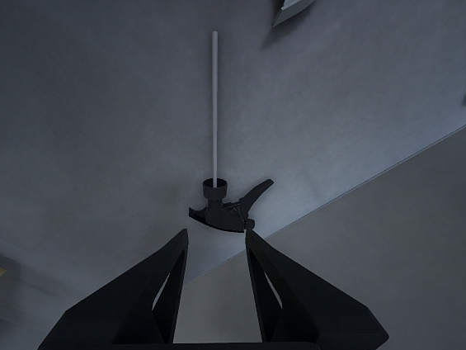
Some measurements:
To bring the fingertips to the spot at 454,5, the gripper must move eighteen centimetres to the right, fifteen centimetres up and eight centimetres forward.
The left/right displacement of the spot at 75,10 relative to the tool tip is eleven centimetres to the left.
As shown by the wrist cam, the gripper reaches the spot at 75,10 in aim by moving up.
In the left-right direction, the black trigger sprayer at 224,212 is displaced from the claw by one centimetre to the right.
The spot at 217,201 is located six centimetres from the end effector's fingertips.
